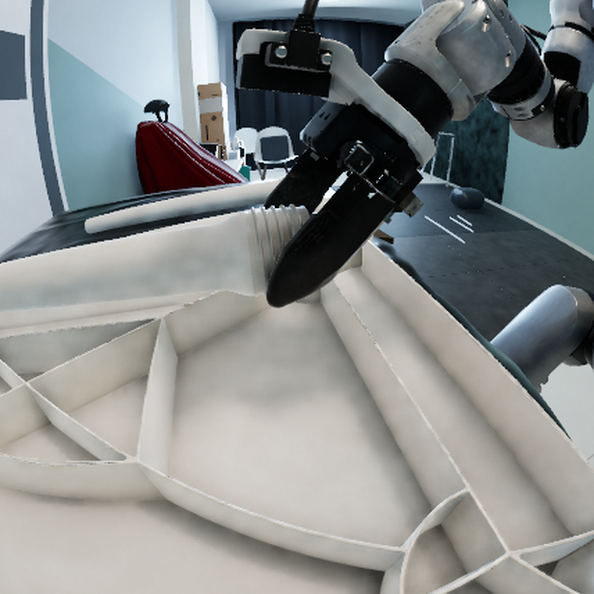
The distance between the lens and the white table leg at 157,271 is 16.2 cm.
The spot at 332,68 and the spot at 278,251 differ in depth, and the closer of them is the spot at 332,68.
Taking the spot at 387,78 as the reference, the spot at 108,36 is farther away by 77.8 cm.
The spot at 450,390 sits 17.5 cm from the camera.
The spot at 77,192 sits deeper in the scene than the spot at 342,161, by 75.7 cm.
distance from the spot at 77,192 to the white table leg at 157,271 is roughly 105.8 cm
